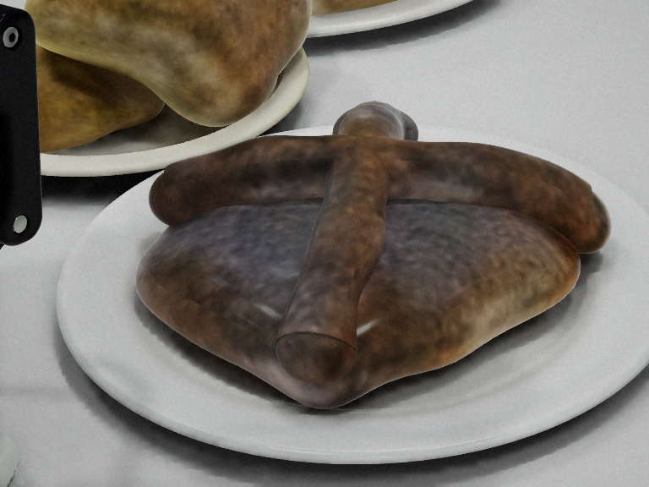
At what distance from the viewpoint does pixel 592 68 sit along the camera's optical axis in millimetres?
654

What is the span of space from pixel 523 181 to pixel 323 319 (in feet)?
0.283

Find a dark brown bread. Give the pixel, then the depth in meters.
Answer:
[269,292], 0.473 meters

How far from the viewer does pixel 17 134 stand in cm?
40.1

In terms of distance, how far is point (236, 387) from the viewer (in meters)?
0.479

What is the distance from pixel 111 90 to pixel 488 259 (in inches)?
7.37

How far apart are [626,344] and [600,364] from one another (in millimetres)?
12

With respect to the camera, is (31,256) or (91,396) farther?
(31,256)

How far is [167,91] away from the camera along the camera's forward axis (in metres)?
0.587

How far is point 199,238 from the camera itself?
0.502 meters

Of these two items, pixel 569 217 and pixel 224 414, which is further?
pixel 569 217

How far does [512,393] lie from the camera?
0.463m

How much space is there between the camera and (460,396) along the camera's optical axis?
1.546ft

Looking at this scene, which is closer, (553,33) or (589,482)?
(589,482)

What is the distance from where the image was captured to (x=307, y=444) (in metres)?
0.442

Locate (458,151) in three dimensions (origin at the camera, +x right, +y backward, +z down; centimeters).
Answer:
(4.0, -50.3, -2.7)

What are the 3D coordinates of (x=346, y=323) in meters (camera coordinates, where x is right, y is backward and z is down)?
(0.006, -0.458, 0.022)

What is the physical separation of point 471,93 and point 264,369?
21.1 centimetres
